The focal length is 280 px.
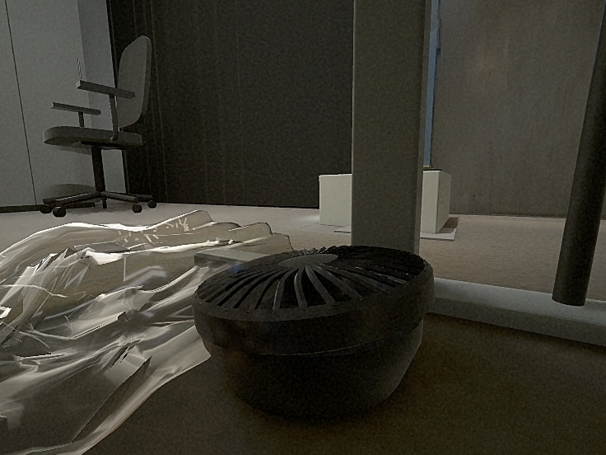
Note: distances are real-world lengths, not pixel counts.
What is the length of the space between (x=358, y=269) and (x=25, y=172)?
2.529 m

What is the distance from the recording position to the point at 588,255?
283 millimetres

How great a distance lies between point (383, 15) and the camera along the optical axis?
0.317 meters

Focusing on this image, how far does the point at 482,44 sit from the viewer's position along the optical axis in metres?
1.263

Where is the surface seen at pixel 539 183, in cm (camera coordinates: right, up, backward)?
(101.4, 18.9, -122.7)

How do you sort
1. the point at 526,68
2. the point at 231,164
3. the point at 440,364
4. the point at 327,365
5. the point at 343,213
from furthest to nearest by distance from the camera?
the point at 231,164
the point at 526,68
the point at 343,213
the point at 440,364
the point at 327,365

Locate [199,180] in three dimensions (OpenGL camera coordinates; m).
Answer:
(-0.846, 0.388, -2.288)

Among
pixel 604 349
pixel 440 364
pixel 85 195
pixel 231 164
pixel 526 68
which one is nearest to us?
pixel 440 364

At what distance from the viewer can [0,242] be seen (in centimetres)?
81.5

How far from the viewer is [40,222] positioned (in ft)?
4.169

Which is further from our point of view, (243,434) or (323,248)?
(323,248)

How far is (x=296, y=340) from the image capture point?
0.160 meters

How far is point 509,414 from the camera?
195mm

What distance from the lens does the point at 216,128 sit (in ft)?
6.910

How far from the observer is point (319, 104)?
5.413 feet

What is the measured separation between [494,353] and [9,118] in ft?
8.728

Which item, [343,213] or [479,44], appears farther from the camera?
[479,44]

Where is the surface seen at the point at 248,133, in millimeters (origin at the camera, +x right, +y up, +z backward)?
(-382, 652, -1955)

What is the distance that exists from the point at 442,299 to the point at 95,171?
208.2 centimetres

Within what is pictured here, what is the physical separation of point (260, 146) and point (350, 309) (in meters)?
1.884

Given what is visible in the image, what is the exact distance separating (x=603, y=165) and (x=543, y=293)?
0.143 metres

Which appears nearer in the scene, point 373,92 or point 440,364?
point 440,364

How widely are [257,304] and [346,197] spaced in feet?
2.852
